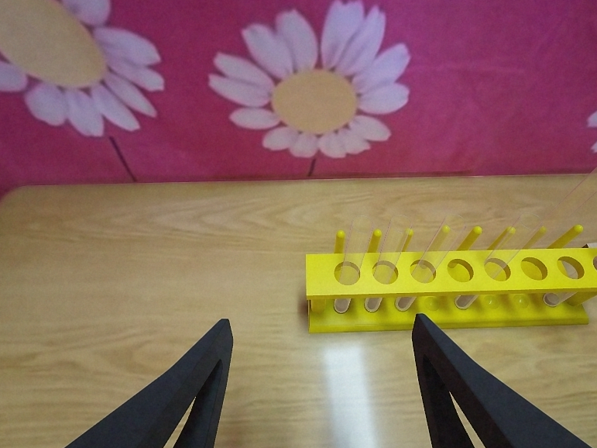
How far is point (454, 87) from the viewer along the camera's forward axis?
12.46 inches

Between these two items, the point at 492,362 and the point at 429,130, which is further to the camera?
the point at 429,130

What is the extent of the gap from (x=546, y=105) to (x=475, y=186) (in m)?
0.120

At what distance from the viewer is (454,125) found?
35.3cm

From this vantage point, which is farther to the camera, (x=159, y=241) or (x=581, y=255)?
(x=159, y=241)

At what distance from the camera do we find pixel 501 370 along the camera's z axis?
0.980ft

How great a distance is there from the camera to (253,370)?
12.35 inches

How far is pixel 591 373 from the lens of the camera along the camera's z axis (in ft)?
0.958

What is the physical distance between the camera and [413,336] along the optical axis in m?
0.126

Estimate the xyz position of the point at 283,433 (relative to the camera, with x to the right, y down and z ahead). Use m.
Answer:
(-0.012, 0.185, 0.283)

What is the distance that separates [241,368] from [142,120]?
284 millimetres

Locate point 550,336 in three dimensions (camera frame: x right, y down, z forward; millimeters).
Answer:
(262, 117, 313)

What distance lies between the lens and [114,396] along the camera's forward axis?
30.9 centimetres

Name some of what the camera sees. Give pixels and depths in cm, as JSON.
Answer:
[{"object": "clear test tube", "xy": [534, 223], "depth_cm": 22.0}]

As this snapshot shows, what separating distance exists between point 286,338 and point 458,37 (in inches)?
12.67

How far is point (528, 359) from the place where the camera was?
0.303 metres

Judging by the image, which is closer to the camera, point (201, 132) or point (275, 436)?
point (275, 436)

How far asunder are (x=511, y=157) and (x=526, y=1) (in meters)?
0.230
